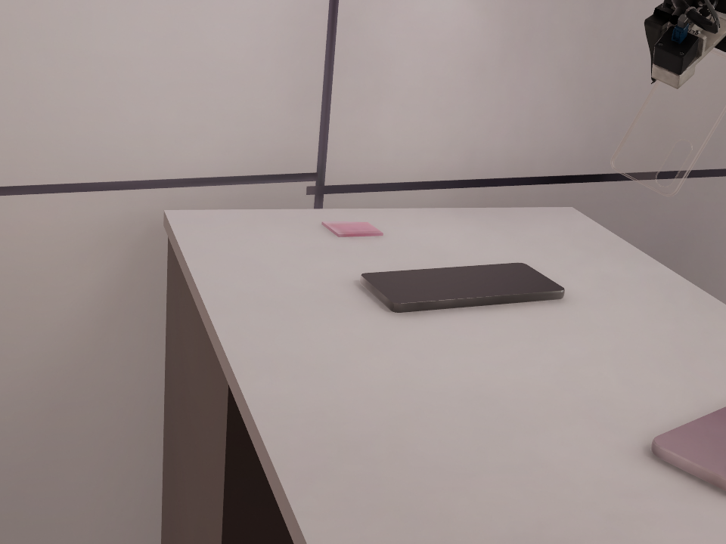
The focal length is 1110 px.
Operator: From the camera, how far is the clear phone case at (638, 162)? Measure in m. Just the number.
Robot: 1.147
Operator: From the viewpoint of this shot, is pixel (521, 269) under 2.3 m away?
Robot: Yes
Operator: Between pixel (526, 291) and the clear phone case at (638, 162), what's the distance? Measure in m. Just the number.
Robot: 0.274
Operator: Estimate the distance that separates pixel (539, 288) and pixel (461, 305). Measure in m. Just the number.
Robot: 0.082
Operator: Not the pixel distance, the real one: how far is pixel (352, 230) from pixel (521, 269)? Measure in m. Just the number.
Robot: 0.182
